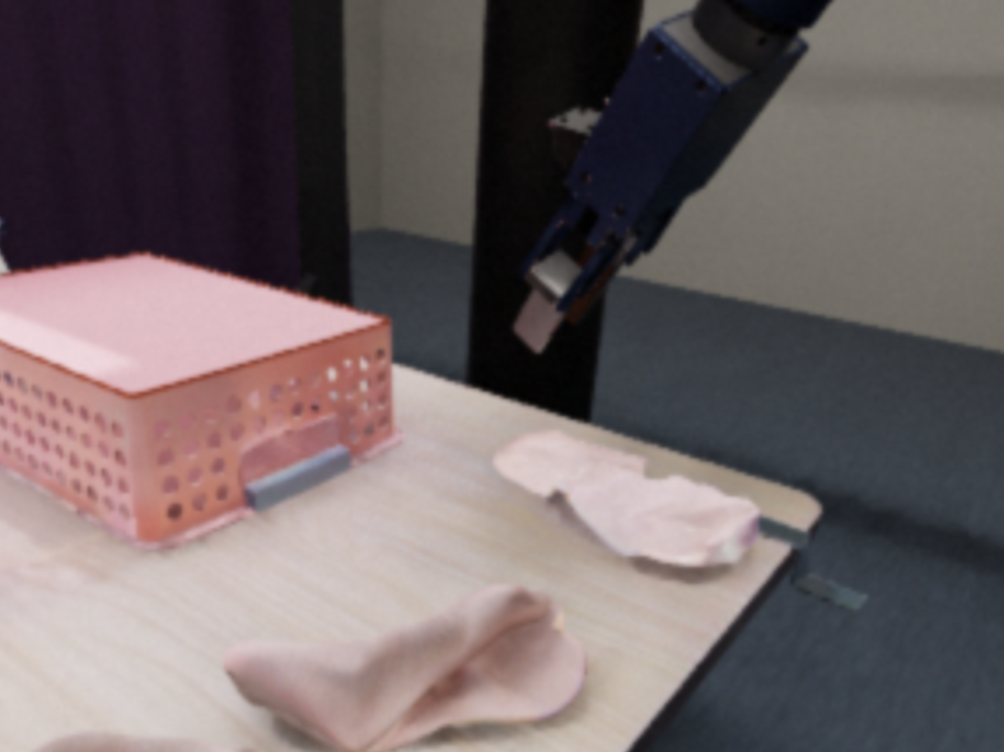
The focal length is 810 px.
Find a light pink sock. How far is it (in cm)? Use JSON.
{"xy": [508, 645], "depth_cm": 35.5}
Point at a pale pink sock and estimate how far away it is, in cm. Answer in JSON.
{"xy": [631, 512], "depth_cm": 45.3}
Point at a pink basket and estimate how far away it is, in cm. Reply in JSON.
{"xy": [148, 337], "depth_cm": 47.4}
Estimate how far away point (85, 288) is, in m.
0.562
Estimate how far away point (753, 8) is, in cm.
30.8
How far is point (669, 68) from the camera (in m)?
0.323
